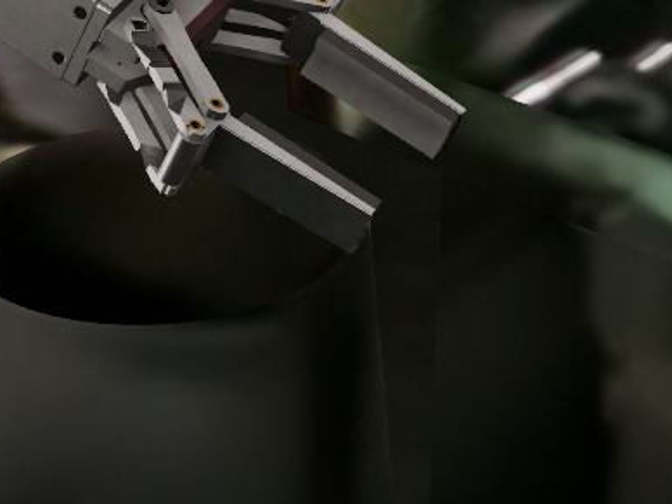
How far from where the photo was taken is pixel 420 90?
206.7 centimetres

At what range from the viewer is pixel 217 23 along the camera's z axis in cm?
206.0

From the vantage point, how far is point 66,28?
6.631 ft

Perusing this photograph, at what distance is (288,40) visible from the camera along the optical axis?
208.3 cm
